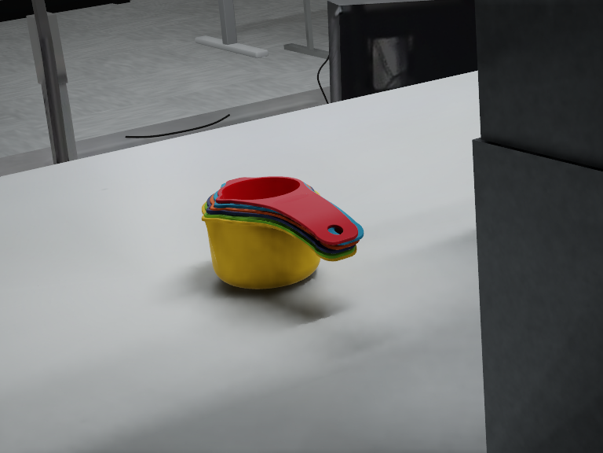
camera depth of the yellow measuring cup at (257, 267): 89.9 cm
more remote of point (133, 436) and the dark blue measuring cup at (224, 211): the dark blue measuring cup at (224, 211)
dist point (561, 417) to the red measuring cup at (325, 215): 34.9 cm
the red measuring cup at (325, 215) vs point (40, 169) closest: the red measuring cup at (325, 215)
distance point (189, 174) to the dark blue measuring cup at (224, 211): 32.1 cm
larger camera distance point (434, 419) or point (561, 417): point (434, 419)
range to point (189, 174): 121.1 cm
